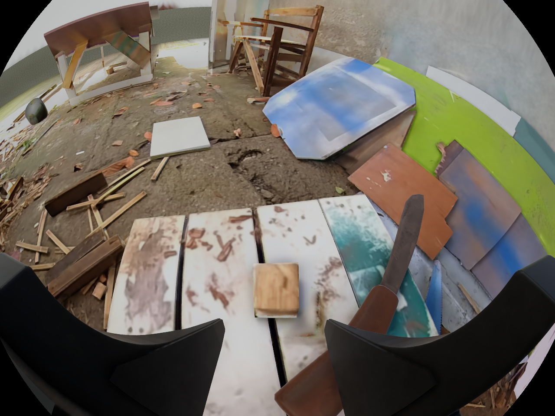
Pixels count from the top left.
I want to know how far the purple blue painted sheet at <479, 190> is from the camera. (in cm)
about 59.0 cm
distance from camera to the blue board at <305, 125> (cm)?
about 99.8 cm
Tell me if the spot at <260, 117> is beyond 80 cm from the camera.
yes
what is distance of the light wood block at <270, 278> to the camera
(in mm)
about 180 mm
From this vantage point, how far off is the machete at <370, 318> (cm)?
about 14.5 cm
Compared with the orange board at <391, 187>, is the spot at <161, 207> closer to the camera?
yes
